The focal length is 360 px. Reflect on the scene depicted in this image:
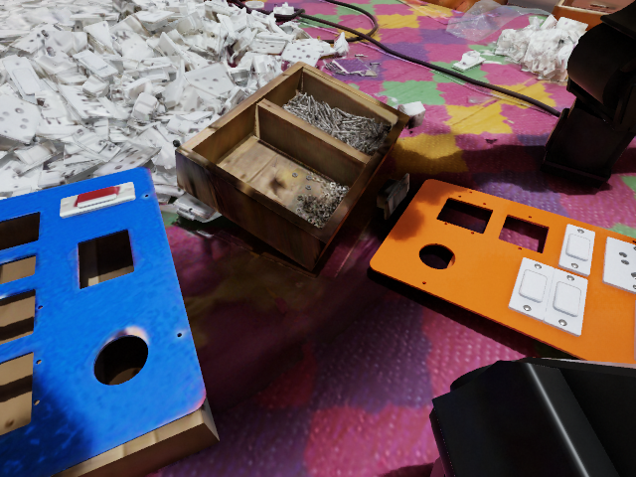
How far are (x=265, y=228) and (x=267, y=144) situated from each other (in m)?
0.124

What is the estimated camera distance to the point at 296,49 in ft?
1.865

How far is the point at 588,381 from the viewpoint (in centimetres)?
8.8

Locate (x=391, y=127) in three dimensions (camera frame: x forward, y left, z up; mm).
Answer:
(411, -84, 127)

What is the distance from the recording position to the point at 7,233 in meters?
0.318

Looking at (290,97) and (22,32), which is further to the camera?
(22,32)

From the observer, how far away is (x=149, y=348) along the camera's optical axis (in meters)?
0.221

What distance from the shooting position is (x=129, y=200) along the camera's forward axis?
30.6 cm

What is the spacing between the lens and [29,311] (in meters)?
0.285

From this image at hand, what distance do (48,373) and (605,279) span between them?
396 mm

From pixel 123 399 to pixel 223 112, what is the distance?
36.1cm

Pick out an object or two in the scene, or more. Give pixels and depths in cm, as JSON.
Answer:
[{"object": "clear plastic wrap", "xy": [494, 15], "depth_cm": 69.5}, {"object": "wooden screw box", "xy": [226, 175], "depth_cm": 30.0}]

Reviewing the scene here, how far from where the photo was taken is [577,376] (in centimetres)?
9.1

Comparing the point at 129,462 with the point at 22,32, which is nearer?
the point at 129,462

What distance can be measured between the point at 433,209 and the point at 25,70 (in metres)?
0.468

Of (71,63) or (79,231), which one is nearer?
(79,231)

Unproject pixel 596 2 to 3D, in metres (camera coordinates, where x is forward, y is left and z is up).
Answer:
(0.701, -0.544, 0.460)

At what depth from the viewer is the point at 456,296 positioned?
0.281 metres
